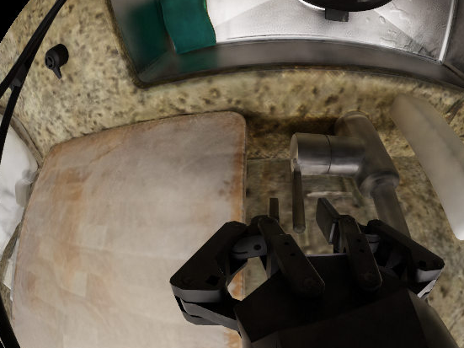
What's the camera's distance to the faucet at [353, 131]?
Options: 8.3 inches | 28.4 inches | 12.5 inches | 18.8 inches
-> 8.3 inches
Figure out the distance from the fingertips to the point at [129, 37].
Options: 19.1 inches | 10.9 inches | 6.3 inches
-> 10.9 inches
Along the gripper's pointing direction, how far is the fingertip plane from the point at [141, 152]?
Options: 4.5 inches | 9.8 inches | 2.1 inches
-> 2.1 inches
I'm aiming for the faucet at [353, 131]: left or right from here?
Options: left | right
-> right
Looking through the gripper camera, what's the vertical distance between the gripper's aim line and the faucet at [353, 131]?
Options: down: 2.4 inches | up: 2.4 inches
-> up: 2.4 inches
